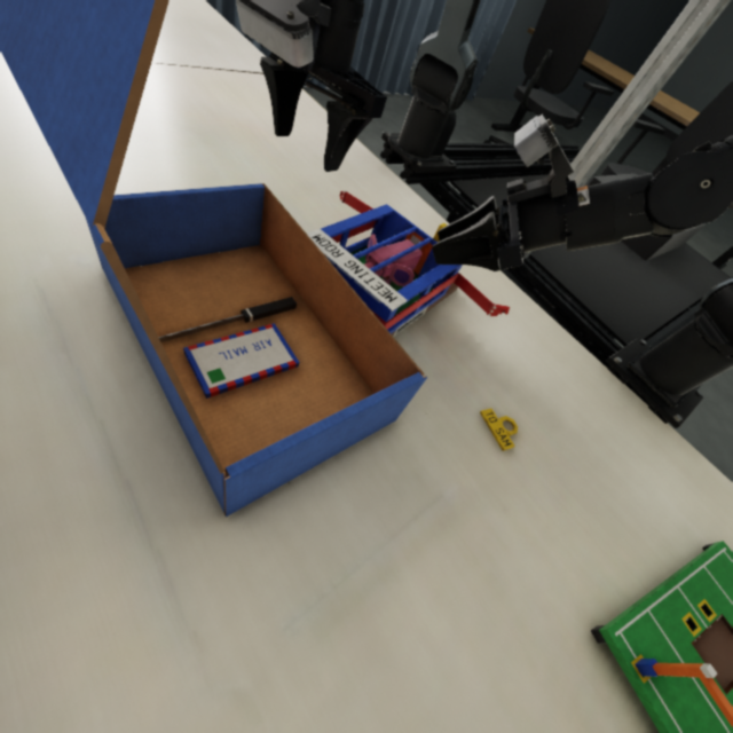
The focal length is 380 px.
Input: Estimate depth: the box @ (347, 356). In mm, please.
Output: 421 millimeters or so.
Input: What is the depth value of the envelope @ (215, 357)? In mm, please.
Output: 367 millimeters or so.
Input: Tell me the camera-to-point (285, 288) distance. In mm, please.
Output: It's about 462 millimeters away.
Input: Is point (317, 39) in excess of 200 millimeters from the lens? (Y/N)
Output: Y
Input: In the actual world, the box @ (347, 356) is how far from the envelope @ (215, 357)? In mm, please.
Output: About 137 millimeters.
